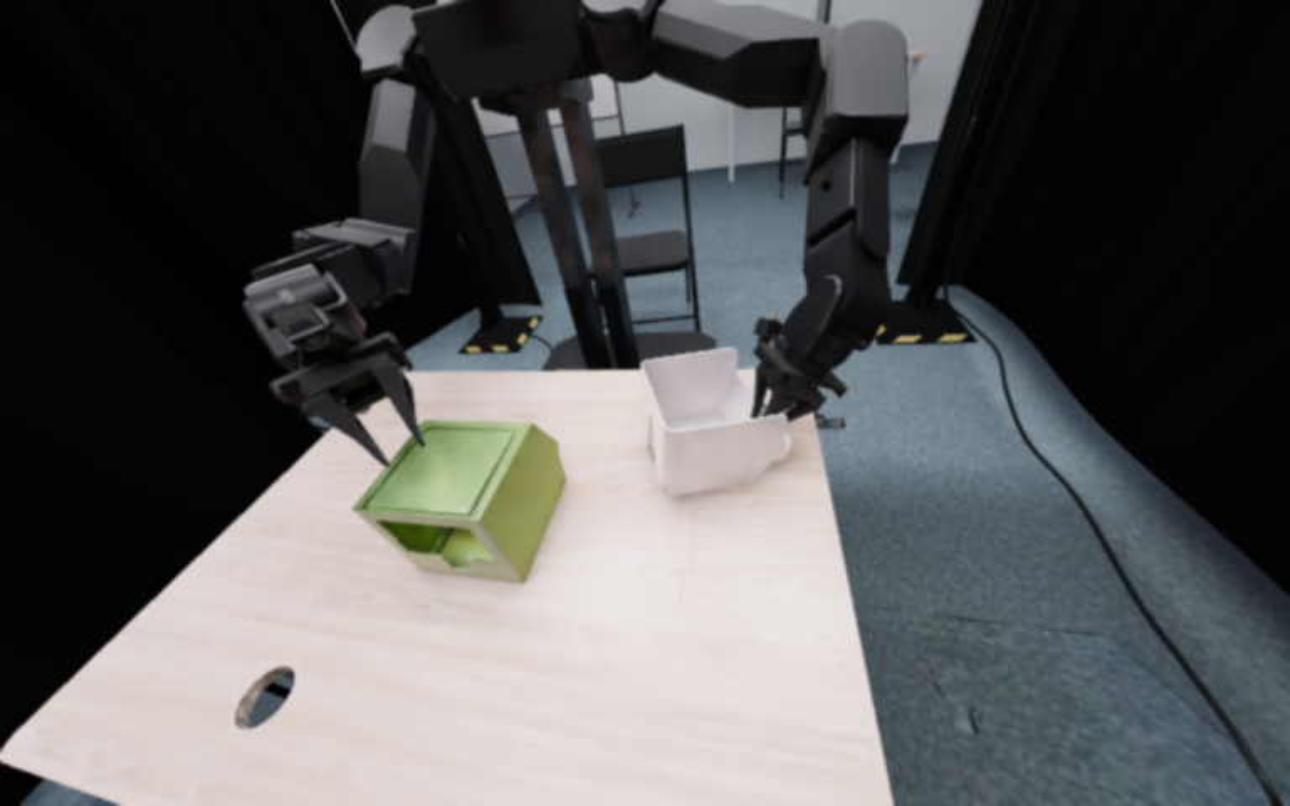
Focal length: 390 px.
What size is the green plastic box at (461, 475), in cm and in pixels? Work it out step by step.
Actual size ≈ 17.0 cm
Endpoints: (449, 574), (468, 421)
Size in the image = √((468 - 449)² + (574 - 421)²) = 154 px
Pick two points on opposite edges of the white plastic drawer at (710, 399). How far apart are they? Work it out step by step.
Actual size ≈ 17.1 cm
Endpoints: (703, 351), (725, 486)
Size in the image = √((725 - 703)² + (486 - 351)²) = 137 px
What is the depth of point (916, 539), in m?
1.01
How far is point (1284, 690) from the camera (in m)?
0.71
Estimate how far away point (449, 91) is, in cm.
67.4
